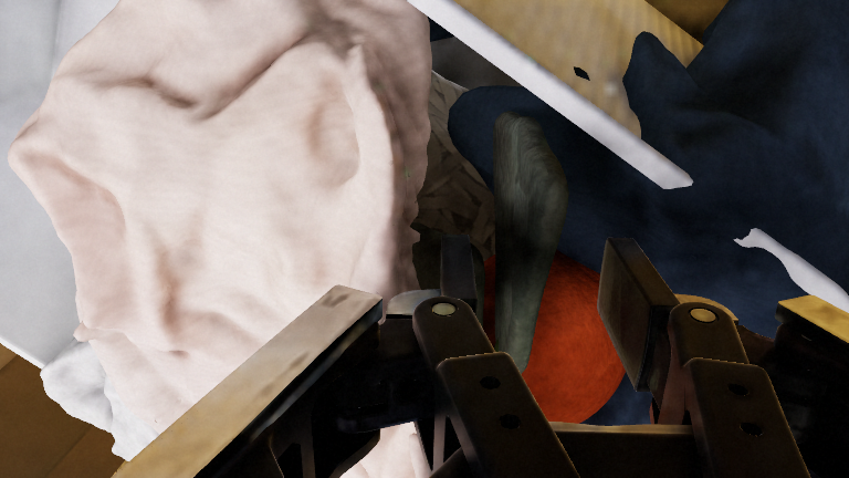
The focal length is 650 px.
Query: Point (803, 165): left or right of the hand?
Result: Right
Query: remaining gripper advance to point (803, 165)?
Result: 15 mm
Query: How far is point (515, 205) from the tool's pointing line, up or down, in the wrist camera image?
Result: 16 mm up
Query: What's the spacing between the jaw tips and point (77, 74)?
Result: 144 mm
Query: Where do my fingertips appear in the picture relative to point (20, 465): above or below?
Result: Above
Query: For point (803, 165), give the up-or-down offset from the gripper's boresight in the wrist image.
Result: 24 mm up
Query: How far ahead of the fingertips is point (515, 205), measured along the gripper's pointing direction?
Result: 6 mm
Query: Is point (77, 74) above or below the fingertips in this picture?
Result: Above
